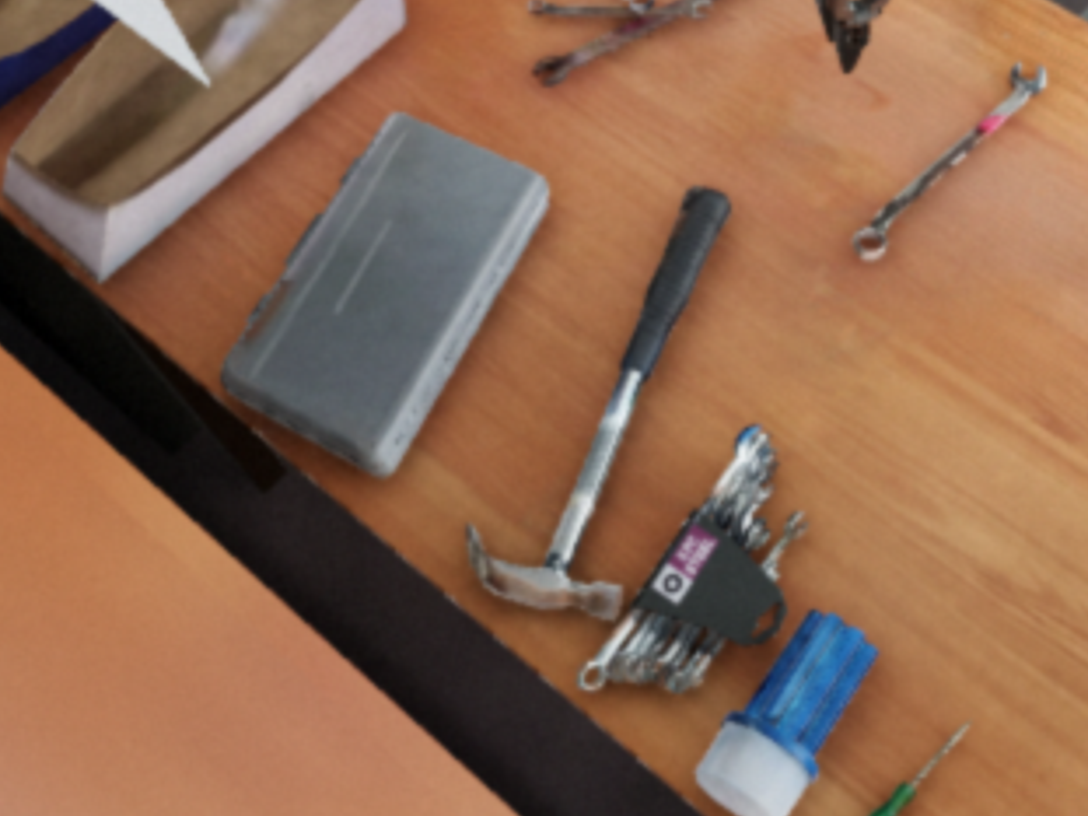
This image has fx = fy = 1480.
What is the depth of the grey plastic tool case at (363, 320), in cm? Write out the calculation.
Physical size ≈ 23.3 cm
Edge pixels: (298, 433), (468, 142)
Apparent size = √((468 − 298)² + (433 − 142)²) = 337 px
Depth = focal length × physical size / apparent size = 1480 × 23.3 / 337 = 102.3 cm
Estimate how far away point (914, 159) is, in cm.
101.7
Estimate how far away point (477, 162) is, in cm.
100.1
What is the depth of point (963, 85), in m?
1.038
